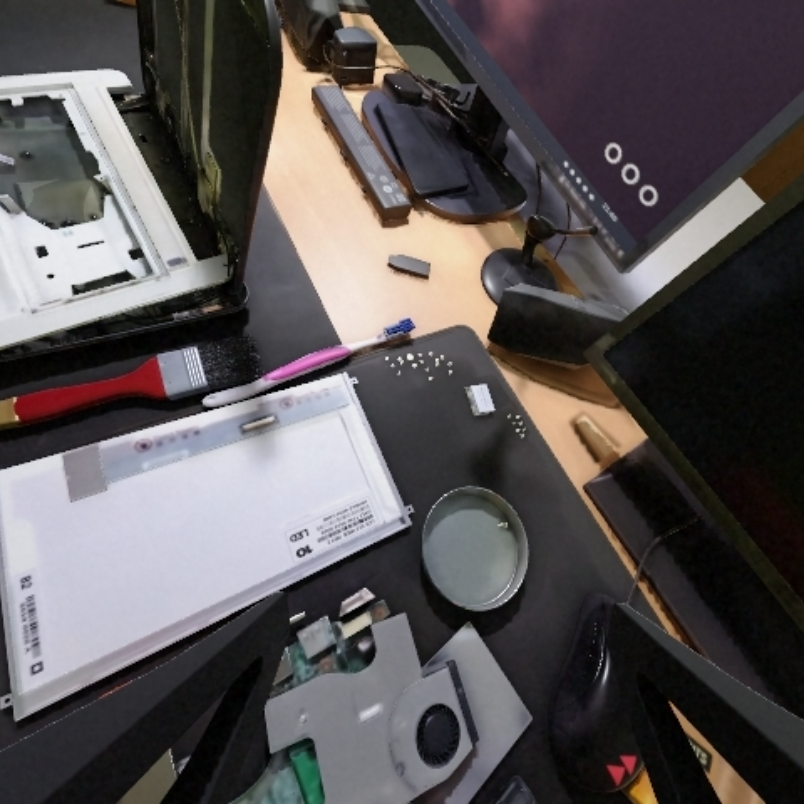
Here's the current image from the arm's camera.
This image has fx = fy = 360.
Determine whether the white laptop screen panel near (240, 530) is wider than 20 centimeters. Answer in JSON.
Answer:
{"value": false}
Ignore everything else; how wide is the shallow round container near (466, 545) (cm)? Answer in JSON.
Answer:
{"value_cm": 8.9}
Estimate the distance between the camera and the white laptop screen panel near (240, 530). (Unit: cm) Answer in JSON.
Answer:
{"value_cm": 25.1}
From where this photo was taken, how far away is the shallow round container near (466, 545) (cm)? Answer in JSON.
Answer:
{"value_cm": 29.3}
